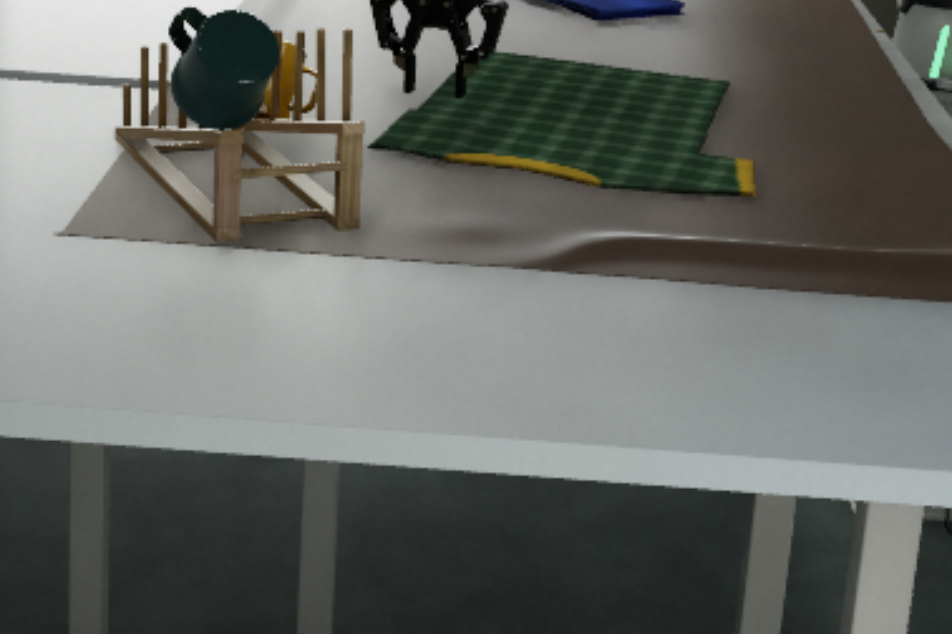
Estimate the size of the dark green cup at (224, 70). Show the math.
Physical span ≈ 9.6 cm
Edge pixels: (224, 10), (224, 130)
Apparent span = 130 − 10 = 120 px
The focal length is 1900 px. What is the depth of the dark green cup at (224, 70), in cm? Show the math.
Depth = focal length × physical span / apparent span = 1900 × 9.6 / 120 = 152.0 cm
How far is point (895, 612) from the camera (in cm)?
135.4
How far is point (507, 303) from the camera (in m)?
1.435
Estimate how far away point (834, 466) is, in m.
1.201
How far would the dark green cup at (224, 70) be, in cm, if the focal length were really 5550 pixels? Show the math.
Depth = focal length × physical span / apparent span = 5550 × 9.6 / 120 = 444.0 cm
